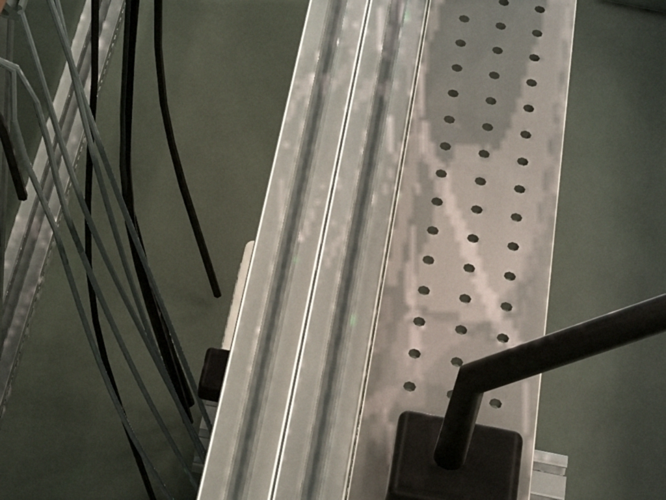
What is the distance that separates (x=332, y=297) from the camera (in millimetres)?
1285

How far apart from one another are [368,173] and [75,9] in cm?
122.9

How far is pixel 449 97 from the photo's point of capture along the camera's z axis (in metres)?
1.41

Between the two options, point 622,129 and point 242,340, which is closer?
point 242,340

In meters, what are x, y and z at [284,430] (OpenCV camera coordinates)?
(-0.027, 0.101, 1.217)

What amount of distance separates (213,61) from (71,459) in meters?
0.60

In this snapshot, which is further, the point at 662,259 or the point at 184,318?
the point at 662,259

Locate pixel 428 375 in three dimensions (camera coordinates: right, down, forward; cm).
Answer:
(5.5, 7.2, 124.8)

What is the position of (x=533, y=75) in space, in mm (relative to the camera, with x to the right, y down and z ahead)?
(132, -115, 1433)

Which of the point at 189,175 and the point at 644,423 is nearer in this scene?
the point at 644,423

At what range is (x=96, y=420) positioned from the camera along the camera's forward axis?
2.14m

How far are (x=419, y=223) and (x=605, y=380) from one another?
38.57 inches

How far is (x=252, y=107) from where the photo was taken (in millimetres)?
2470

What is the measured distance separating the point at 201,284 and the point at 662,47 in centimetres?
70.5

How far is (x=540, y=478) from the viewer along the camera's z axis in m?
2.12

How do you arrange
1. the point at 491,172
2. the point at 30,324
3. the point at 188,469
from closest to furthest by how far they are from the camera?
the point at 491,172, the point at 188,469, the point at 30,324

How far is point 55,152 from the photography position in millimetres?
2172

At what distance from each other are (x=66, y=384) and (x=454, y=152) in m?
0.89

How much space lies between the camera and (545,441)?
2.20m

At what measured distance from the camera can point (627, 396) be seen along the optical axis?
2257mm

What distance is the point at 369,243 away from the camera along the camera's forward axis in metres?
1.32

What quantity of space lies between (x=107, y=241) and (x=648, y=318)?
1.32 m

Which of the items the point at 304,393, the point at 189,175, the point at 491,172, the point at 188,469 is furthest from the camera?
the point at 189,175
